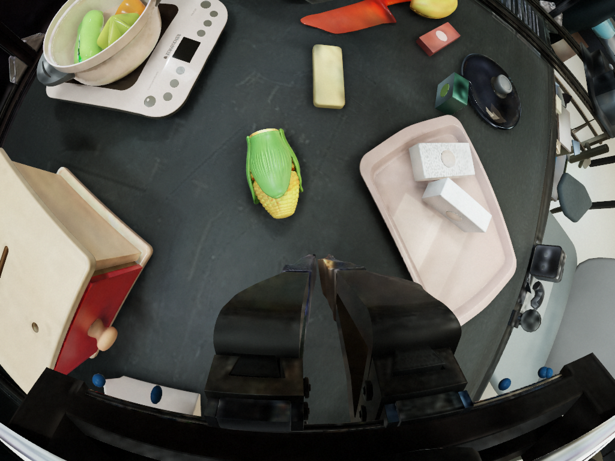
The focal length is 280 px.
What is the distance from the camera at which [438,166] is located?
0.862ft

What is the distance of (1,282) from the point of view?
4.70 inches

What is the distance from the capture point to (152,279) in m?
0.244

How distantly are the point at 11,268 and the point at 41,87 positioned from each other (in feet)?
0.865

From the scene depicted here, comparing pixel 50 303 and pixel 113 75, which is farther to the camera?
pixel 113 75

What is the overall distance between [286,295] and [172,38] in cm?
27.8

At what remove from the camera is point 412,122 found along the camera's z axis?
0.285m

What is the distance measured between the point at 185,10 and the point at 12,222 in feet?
0.832

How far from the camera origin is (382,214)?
264 millimetres

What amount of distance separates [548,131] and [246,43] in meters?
0.467

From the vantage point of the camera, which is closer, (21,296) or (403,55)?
(21,296)

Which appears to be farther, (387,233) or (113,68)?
(387,233)

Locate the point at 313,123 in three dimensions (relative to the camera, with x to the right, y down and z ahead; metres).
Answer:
(0.006, -0.106, 0.268)

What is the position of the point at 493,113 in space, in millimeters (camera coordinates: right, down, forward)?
(241, -151, 291)

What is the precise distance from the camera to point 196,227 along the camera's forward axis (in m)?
0.251

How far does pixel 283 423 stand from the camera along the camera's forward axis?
44 millimetres

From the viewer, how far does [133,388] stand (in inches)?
8.51
